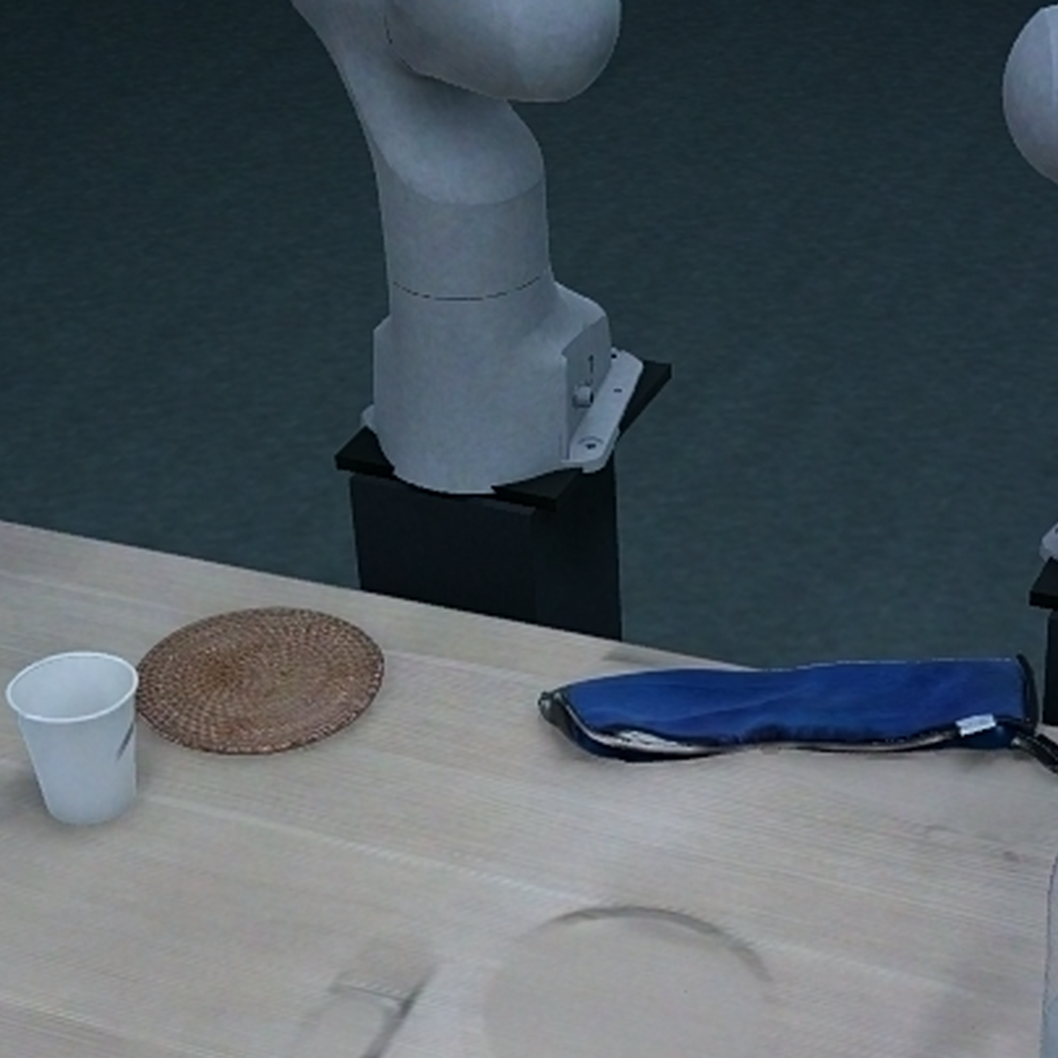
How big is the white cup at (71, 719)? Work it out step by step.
True size ≈ 9.9 cm
Edge pixels: (71, 653), (71, 822)
Size in the image = 822 - 653 = 169 px
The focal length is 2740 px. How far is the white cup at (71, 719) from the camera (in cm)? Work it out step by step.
Depth = focal length × true size / size in the image = 2740 × 9.9 / 169 = 160.5 cm
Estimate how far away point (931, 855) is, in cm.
152.7
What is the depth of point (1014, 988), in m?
1.432
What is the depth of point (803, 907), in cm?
149.5
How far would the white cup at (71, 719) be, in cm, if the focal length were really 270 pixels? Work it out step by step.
Depth = focal length × true size / size in the image = 270 × 9.9 / 169 = 15.8 cm
